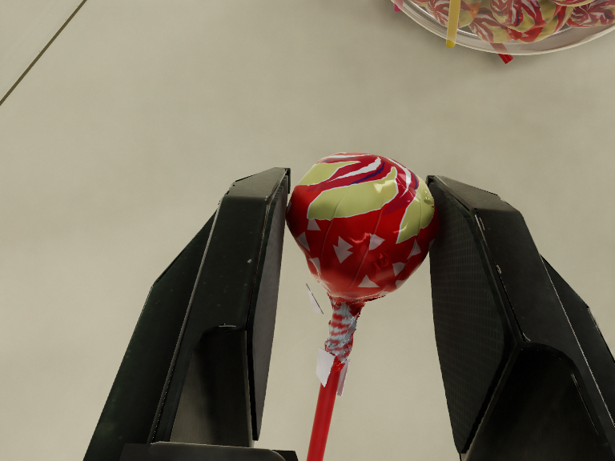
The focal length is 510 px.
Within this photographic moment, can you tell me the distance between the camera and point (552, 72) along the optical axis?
0.210 metres

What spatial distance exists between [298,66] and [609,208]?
0.137 meters

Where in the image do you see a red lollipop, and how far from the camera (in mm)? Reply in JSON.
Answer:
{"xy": [346, 232], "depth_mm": 82}

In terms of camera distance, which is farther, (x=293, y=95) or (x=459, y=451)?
(x=293, y=95)

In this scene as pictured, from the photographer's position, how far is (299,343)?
0.195 m

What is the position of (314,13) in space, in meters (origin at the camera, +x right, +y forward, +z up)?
(0.003, 0.211, 0.090)

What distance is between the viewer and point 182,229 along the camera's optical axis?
200 mm

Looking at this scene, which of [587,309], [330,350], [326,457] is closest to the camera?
[587,309]

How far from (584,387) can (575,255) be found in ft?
0.551

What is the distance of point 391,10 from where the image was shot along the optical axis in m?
0.212

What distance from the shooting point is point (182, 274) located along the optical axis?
73mm

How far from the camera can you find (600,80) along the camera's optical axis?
8.25 inches

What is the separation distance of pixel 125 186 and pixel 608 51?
0.670ft

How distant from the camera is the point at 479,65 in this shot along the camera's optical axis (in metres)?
0.209

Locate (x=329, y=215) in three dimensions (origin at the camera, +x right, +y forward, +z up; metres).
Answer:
(0.004, 0.084, 0.002)

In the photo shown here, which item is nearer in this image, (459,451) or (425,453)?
(459,451)

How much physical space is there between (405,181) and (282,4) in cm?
15.4

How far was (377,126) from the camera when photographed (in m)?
0.206
